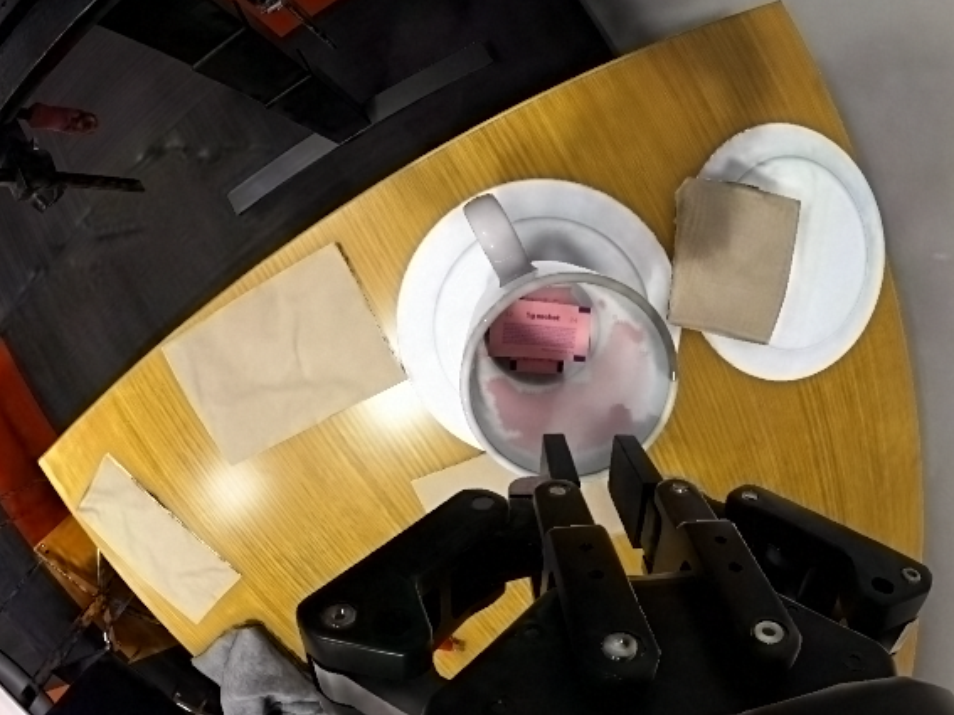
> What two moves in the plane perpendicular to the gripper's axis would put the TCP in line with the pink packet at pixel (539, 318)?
Aligning the claw with the pink packet at pixel (539, 318) in the tool frame takes 0.4 cm to the left and 2.2 cm up.
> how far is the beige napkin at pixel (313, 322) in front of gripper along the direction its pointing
Something like 16.4 cm.
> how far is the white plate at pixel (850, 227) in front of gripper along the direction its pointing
Something like 16.4 cm.
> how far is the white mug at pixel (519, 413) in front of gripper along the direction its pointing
Something like 9.7 cm.
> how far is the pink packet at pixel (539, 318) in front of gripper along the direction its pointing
Something like 14.5 cm.
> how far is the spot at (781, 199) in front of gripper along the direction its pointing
Something like 16.1 cm.
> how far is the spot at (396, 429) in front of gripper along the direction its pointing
Something like 16.7 cm.
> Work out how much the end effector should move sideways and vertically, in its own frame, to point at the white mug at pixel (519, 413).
Aligning the claw with the white mug at pixel (519, 413) in the tool frame takes 1.8 cm to the left and 2.0 cm down.
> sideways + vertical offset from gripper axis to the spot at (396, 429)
The in-plane displacement from the gripper axis to the spot at (396, 429) amounts to 9.9 cm to the left and 5.9 cm down.
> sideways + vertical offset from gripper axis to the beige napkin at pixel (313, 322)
The gripper should go 15.0 cm to the left and 1.7 cm up.
